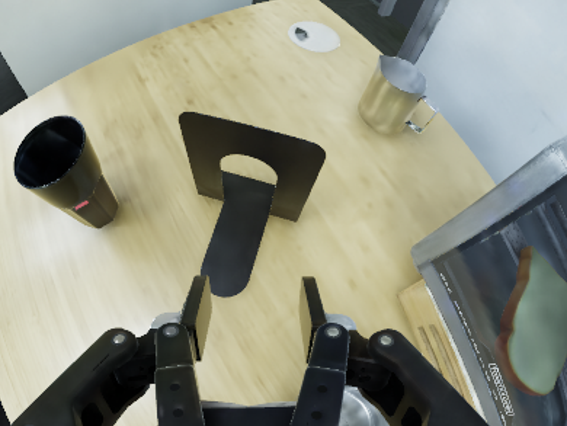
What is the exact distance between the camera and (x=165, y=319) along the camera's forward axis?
0.385ft

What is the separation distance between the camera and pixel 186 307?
0.398 feet

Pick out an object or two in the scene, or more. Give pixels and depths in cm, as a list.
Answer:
- silver milk pitcher [399, 93]: 36.7 cm
- black cup [63, 151]: 27.7 cm
- black bookend [205, 140]: 25.7 cm

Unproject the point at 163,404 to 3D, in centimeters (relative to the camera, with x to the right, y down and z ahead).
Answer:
(-3.1, 5.0, 7.0)

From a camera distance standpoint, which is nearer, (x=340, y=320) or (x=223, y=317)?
(x=340, y=320)

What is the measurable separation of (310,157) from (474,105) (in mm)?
564

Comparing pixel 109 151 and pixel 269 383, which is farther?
pixel 109 151

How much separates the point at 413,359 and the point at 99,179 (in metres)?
0.302

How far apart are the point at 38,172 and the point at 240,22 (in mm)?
423

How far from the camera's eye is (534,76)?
0.443 metres

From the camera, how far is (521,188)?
0.581ft

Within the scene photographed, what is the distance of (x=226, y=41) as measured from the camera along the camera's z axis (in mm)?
481

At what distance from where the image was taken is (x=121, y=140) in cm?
38.5

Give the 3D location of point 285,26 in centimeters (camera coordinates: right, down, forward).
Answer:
(0.8, -33.1, 51.4)

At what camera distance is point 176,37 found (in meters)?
0.476

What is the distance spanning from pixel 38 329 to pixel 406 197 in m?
0.481

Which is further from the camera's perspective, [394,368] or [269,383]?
[269,383]

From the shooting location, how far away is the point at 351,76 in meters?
0.479
